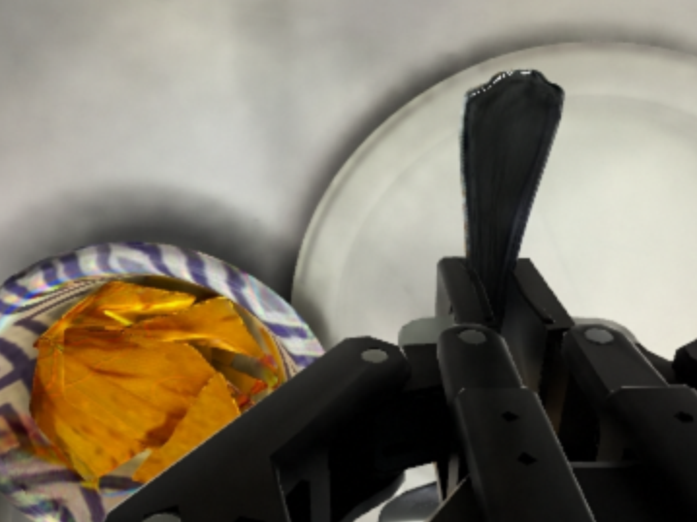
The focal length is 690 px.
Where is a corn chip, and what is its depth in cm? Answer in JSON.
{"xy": [144, 383], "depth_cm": 28.2}
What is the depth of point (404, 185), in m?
0.265
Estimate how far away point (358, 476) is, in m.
0.123
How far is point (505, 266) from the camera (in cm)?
15.6
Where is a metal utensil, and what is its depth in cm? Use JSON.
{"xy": [497, 127], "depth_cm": 13.7}
